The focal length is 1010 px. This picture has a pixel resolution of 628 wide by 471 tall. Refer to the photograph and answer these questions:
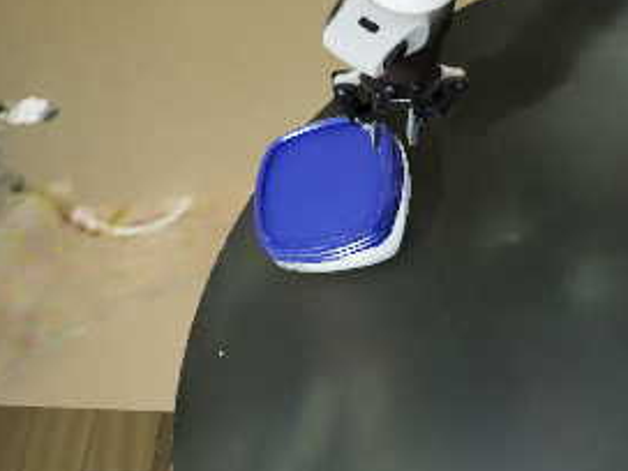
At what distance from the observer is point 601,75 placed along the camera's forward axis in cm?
118.4

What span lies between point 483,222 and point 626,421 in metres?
0.282

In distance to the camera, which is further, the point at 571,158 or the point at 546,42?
the point at 546,42

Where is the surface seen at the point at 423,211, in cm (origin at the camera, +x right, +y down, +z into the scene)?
(13.1, -2.9, 120.2)

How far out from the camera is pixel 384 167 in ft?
3.708

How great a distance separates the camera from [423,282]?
3.801ft

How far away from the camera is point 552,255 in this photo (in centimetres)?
110.6

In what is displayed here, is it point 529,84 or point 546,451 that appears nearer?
point 546,451

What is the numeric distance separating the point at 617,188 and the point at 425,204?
0.222 metres

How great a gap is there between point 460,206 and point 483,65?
7.82 inches

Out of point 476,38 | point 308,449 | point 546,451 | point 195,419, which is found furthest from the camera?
point 476,38

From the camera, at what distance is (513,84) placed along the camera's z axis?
48.42 inches

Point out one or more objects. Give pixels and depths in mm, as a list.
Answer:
- blue-lidded container [303, 204]: 1164 mm

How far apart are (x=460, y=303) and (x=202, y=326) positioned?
33.4 cm

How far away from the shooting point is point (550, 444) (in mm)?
1014

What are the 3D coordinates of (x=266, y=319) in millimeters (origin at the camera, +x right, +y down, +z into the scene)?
(-57, 102, 1227)

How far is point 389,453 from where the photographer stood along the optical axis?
108.3cm

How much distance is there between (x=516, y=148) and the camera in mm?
1187
